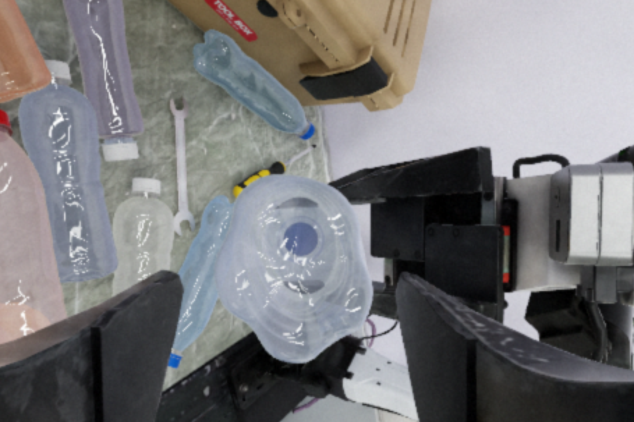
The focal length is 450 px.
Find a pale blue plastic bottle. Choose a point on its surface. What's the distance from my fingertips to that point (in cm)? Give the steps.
Where the fingertips would meet: at (288, 269), depth ≈ 14.5 cm
Pale blue plastic bottle: at (304, 279), depth ≈ 13.3 cm
Ahead = object depth − fingertip depth = 13.3 − 14.5 = -1.2 cm
Right of the fingertips ≈ 0.5 cm
Down from the fingertips ≈ 0.2 cm
Straight-line distance = √(ahead² + right² + down²) = √((-1.2)² + 0.5² + 0.2²) = 1.3 cm
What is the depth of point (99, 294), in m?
0.502
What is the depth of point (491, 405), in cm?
8.8
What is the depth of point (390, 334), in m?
0.975
